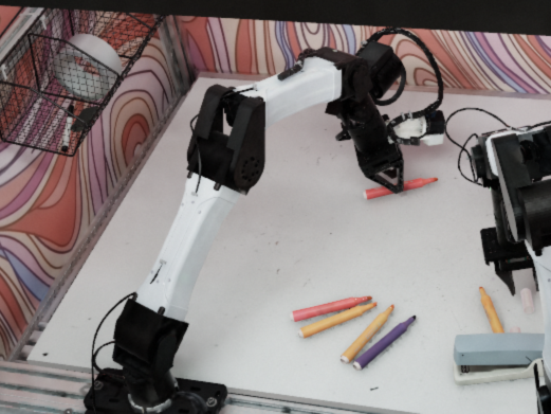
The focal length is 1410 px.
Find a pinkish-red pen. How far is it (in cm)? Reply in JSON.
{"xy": [332, 307], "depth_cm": 207.6}
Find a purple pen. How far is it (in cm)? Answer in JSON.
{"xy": [377, 346], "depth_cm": 199.8}
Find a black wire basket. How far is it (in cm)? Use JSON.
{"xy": [41, 15], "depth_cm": 213.6}
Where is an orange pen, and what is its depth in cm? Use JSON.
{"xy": [346, 358], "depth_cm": 199.2}
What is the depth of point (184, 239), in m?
1.914
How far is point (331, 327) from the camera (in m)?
2.062
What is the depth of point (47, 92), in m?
2.174
